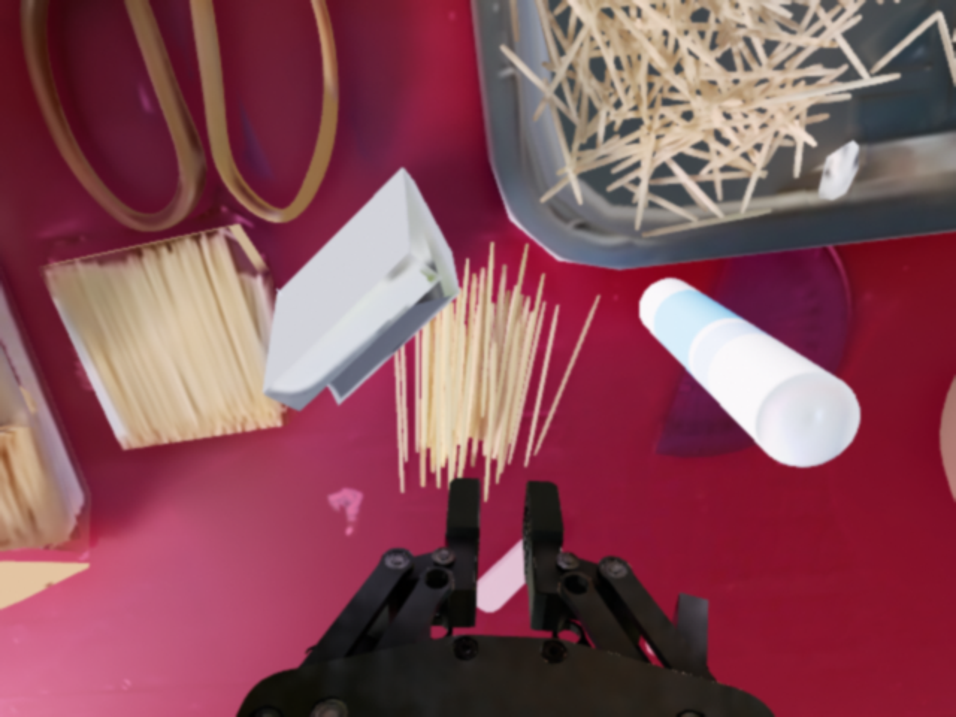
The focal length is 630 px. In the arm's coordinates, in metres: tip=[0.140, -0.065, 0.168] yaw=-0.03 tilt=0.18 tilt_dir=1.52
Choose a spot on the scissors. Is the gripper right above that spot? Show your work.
Scissors: at (184, 206)
Going straight down, the gripper lands at: (495, 403)
Gap right in the image ~ -0.107 m
Gap up in the image ~ 0.068 m
Image right, in the arm's axes = (cos(yaw), sin(yaw)) = (cos(-0.03), sin(-0.03)) = (1.000, -0.030)
Image up, in the arm's axes = (-sin(yaw), cos(yaw)) = (0.030, 1.000)
Move = gap right * image right + gap up * image up = -0.107 * (1.000, -0.030) + 0.068 * (0.030, 1.000) = (-0.105, 0.071) m
New position = tip + move = (0.140, -0.065) + (-0.105, 0.071) = (0.035, 0.006) m
Length of the move = sqrt((-0.105)**2 + 0.071**2) = 0.127 m
Lined up (within 0.02 m)? 0.127 >= 0.02, so no
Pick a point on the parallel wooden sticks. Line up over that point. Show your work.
Parallel wooden sticks: at (191, 324)
Going straight down, the gripper lands at: (495, 403)
Gap right in the image ~ -0.107 m
Gap up in the image ~ 0.028 m
Image right, in the arm's axes = (cos(yaw), sin(yaw)) = (cos(-0.03), sin(-0.03)) = (1.000, -0.030)
Image up, in the arm's axes = (-sin(yaw), cos(yaw)) = (0.030, 1.000)
Move = gap right * image right + gap up * image up = -0.107 * (1.000, -0.030) + 0.028 * (0.030, 1.000) = (-0.106, 0.031) m
New position = tip + move = (0.140, -0.065) + (-0.106, 0.031) = (0.034, -0.034) m
Length of the move = sqrt((-0.106)**2 + 0.031**2) = 0.110 m
Lined up to begin with (within 0.02 m)? 0.110 >= 0.02, so no
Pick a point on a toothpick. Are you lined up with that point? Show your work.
Toothpick: at (756, 35)
Going straight down, the gripper lands at: (495, 403)
Gap right in the image ~ 0.072 m
Gap up in the image ~ 0.125 m
Image right, in the arm's axes = (cos(yaw), sin(yaw)) = (cos(-0.03), sin(-0.03)) = (1.000, -0.030)
Image up, in the arm's axes = (-sin(yaw), cos(yaw)) = (0.030, 1.000)
Move = gap right * image right + gap up * image up = 0.072 * (1.000, -0.030) + 0.125 * (0.030, 1.000) = (0.076, 0.123) m
New position = tip + move = (0.140, -0.065) + (0.076, 0.123) = (0.216, 0.058) m
Length of the move = sqrt(0.076**2 + 0.123**2) = 0.145 m
Lined up (within 0.02 m)? 0.145 >= 0.02, so no
